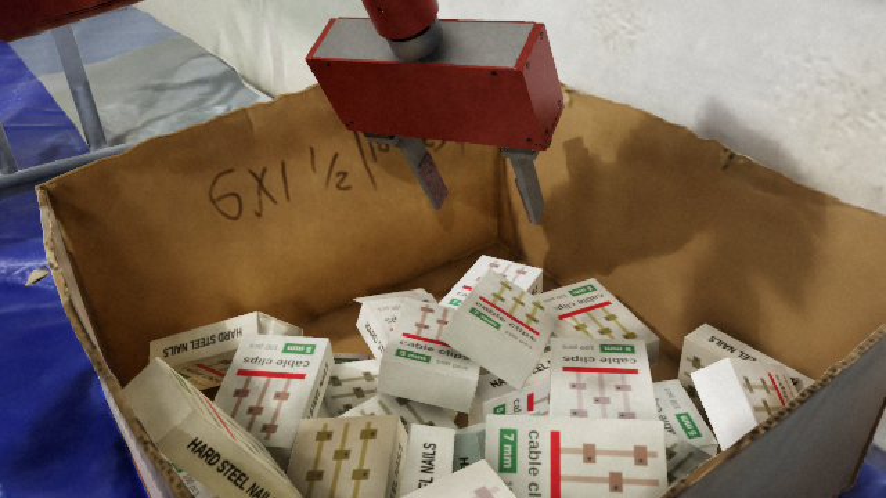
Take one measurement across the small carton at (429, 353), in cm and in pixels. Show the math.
Actual size: about 6.2 cm
Edges: (387, 343), (480, 365)
Size in pixels = sqrt((480 - 387)^2 + (365 - 343)^2) = 96 px
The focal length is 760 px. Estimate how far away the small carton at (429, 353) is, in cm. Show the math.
Distance from the camera = focal length * actual size / size in pixels = 760 * 6.2 / 96 = 49.1 cm
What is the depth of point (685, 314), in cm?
58.6
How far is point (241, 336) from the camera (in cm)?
54.6
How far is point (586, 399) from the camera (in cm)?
45.4
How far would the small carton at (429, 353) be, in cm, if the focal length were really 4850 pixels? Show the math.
Distance from the camera = focal length * actual size / size in pixels = 4850 * 6.2 / 96 = 313.2 cm
